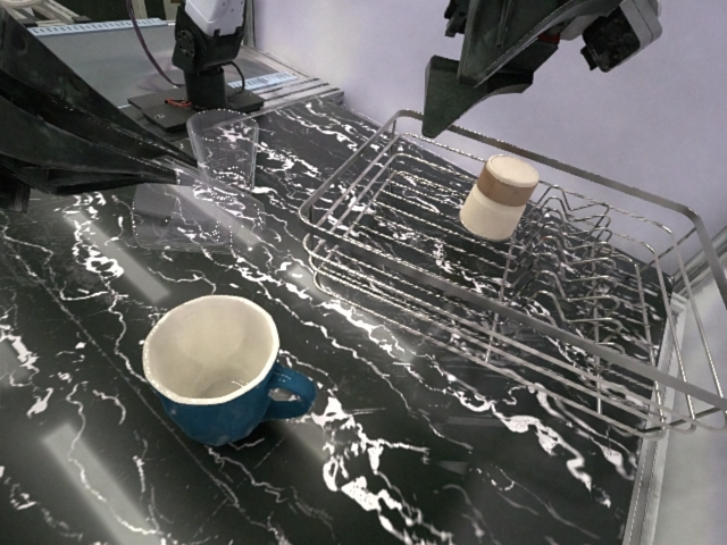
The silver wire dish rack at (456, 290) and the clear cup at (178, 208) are 209 mm apart.
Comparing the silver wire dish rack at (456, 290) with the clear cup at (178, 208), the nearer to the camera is the clear cup.
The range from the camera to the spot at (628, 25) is 290 mm.
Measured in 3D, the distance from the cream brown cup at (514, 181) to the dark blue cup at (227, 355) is 361 mm.
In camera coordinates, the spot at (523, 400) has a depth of 381 mm.
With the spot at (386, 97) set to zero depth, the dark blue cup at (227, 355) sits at -468 mm.
